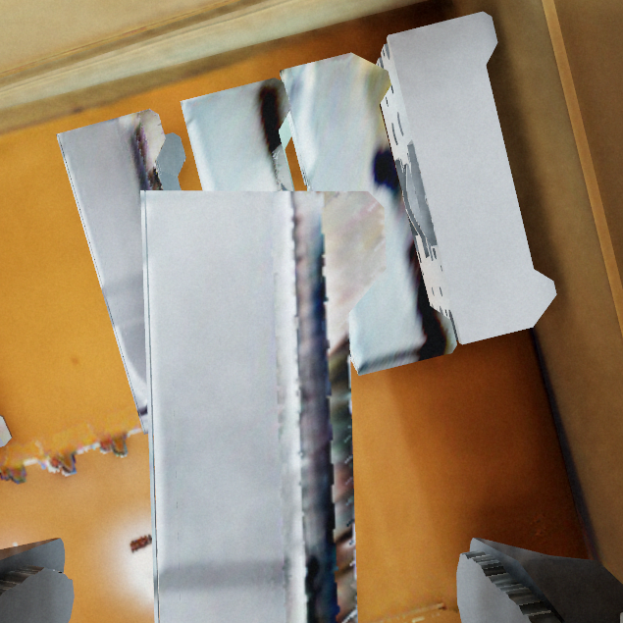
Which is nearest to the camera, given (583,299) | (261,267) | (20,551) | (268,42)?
(20,551)

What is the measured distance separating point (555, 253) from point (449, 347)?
6.0 centimetres

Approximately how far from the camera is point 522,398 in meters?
0.451

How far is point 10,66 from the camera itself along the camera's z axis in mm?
301

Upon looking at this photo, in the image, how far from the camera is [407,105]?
14.52 inches

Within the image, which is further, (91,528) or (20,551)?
(91,528)

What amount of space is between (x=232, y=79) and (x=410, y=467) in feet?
0.711

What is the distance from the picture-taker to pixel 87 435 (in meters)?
0.449

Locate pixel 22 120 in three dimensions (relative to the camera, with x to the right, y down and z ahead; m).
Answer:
(-0.145, -0.096, 0.438)

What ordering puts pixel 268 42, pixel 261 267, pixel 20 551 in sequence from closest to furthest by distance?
pixel 20 551 < pixel 261 267 < pixel 268 42

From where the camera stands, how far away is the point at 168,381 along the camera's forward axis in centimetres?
15.8

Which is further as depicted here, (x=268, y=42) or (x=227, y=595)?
(x=268, y=42)

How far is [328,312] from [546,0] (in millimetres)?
203

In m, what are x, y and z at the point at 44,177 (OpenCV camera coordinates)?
(-0.135, -0.068, 0.440)

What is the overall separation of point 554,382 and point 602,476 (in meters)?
0.057

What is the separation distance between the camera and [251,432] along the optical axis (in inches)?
6.23

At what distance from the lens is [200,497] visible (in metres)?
0.158

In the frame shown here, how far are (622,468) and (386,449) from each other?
0.418 feet

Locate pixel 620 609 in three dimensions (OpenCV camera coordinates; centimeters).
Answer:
(3.6, 3.5, 10.4)

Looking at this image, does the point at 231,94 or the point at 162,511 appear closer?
the point at 162,511

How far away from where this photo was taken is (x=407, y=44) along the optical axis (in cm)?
36.7

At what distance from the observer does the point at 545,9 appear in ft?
1.013
